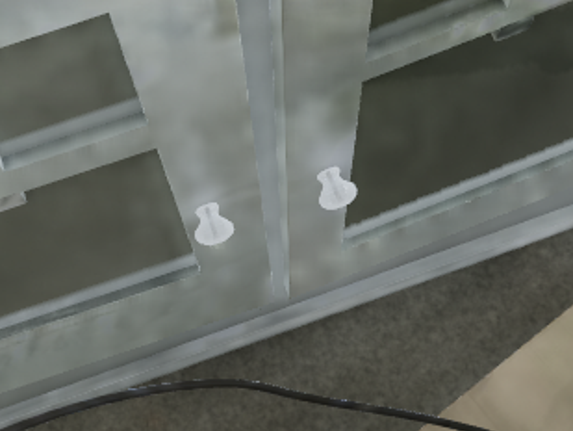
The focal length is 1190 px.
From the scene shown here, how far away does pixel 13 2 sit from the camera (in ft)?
1.921

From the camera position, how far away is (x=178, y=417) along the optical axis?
4.858 ft

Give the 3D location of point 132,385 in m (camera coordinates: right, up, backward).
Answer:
(-0.192, -0.210, -1.487)

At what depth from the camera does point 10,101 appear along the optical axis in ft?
2.329

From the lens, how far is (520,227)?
1.525m

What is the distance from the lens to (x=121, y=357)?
143.3 centimetres

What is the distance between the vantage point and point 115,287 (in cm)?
115.5

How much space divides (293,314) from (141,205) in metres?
0.563

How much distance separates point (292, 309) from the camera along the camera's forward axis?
1497 mm

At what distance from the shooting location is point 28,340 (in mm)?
1189

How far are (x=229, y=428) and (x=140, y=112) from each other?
2.496 feet

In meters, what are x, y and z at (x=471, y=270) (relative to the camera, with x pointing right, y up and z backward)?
(0.232, -0.068, -1.530)

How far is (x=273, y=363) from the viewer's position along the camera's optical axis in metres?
1.499

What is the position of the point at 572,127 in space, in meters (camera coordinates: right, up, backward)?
(0.287, 0.090, -1.225)
